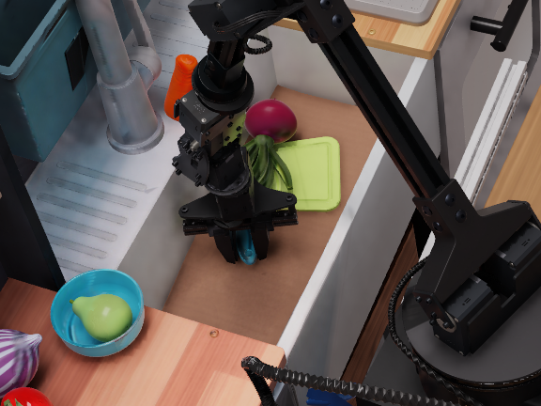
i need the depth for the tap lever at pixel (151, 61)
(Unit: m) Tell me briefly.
Roughly 1.4m.
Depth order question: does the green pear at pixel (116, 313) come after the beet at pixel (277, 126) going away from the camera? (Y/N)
N.
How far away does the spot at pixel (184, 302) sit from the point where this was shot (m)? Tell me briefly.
Depth: 1.5m.
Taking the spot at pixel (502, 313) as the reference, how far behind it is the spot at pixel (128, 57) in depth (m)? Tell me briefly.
About 0.2m further away.
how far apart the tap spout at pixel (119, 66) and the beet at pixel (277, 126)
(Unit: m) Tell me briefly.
About 0.2m, straight-line.
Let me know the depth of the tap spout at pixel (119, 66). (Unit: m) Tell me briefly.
It's 1.4m away.
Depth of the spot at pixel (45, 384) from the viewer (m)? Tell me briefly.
Close to 1.3m.
